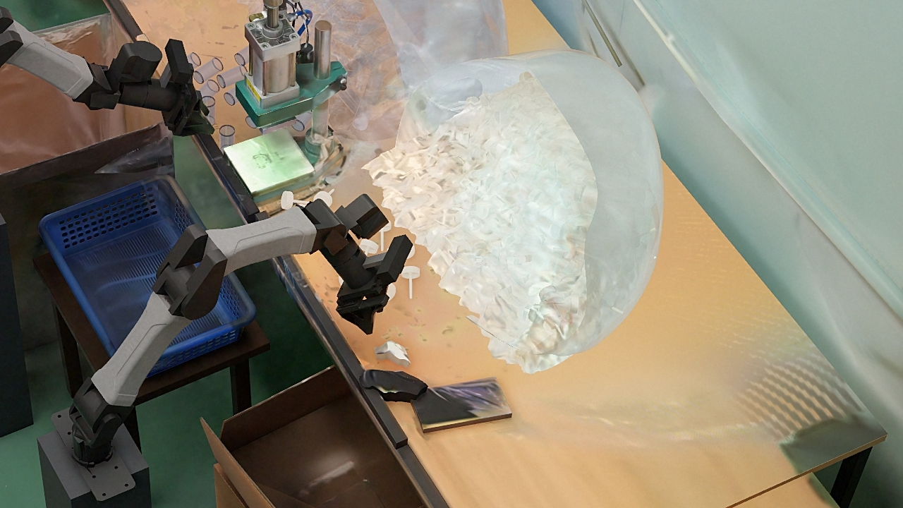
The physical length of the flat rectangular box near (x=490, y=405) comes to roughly 0.5 feet.
